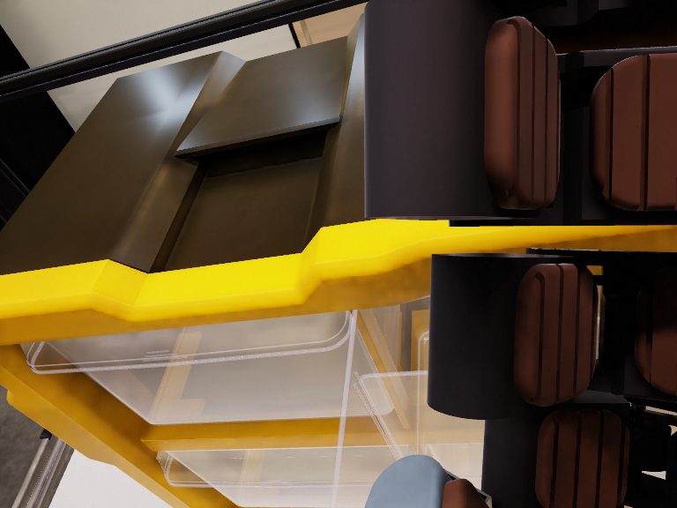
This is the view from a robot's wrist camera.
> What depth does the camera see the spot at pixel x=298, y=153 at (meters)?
0.195 m
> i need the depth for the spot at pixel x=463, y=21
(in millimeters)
46 mm
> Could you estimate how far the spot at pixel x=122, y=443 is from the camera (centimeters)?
23.1 cm
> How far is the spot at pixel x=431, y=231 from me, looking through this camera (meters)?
0.128 m
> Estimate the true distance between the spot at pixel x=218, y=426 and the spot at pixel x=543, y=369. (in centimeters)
19.3 cm
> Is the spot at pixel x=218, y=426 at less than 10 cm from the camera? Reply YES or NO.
NO
